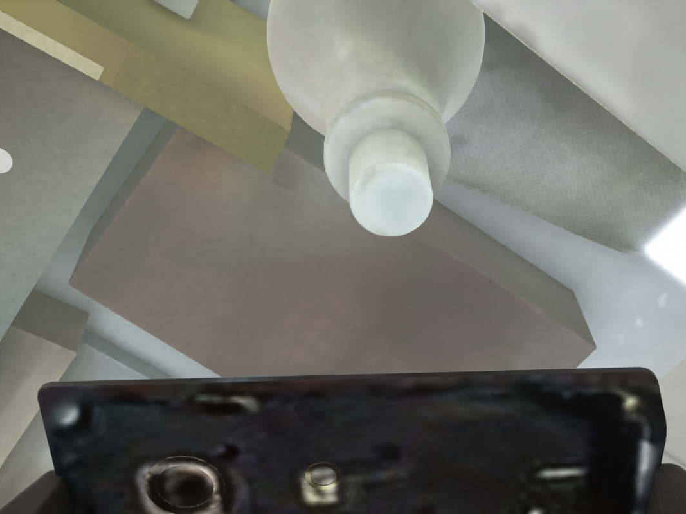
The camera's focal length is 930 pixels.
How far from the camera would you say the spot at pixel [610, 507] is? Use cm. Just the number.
10.7
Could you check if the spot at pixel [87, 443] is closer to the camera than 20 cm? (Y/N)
Y.
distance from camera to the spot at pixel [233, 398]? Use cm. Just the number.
9.9
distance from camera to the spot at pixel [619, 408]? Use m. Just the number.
0.100
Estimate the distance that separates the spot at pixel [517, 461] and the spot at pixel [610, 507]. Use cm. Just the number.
1.4
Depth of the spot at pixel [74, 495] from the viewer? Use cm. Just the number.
10.6
